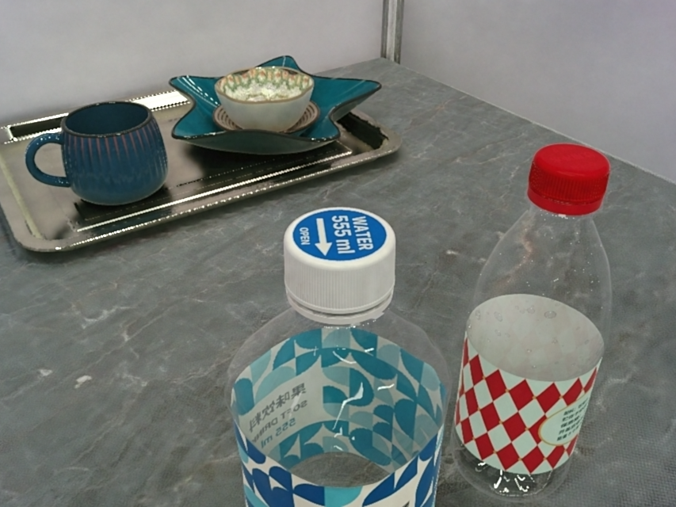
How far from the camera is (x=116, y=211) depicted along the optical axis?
55.5 cm

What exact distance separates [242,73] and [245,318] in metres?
0.313

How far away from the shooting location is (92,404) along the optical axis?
38.3 cm

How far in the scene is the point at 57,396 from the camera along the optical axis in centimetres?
38.8

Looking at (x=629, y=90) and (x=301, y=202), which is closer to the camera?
(x=301, y=202)

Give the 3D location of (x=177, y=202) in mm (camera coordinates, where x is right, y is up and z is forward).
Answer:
(-134, 43, 566)

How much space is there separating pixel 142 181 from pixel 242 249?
10.8cm

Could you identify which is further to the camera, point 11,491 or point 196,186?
point 196,186

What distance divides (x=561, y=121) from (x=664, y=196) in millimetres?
194

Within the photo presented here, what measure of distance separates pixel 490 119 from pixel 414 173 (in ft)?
0.491

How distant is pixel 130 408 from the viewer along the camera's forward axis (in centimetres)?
38.1

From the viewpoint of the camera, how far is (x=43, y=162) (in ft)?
2.047

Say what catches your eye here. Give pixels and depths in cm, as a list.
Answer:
- clear bottle (545, 285): 26.2 cm
- dark blue mug (111, 139): 52.0 cm
- small patterned bowl (273, 97): 67.7 cm

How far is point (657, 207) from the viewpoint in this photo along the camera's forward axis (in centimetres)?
56.2

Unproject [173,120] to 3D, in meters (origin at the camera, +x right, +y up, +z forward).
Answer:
(-0.171, 0.138, 0.704)

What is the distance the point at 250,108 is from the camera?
602mm

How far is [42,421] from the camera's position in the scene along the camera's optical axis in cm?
37.3

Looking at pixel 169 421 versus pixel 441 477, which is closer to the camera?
pixel 441 477
